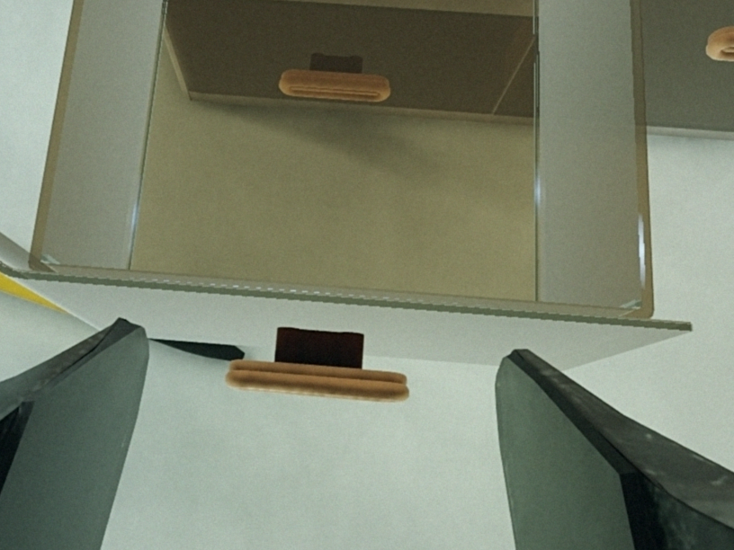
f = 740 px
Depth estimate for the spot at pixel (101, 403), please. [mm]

Approximately 119 mm.

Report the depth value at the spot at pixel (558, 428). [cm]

The camera is 11.3 cm from the spot at pixel (558, 428).

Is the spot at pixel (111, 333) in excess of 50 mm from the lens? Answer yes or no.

yes

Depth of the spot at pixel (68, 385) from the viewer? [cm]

Maybe 10.3 cm.

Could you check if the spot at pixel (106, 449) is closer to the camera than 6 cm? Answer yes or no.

no

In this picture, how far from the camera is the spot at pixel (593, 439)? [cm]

10.1 cm from the camera.

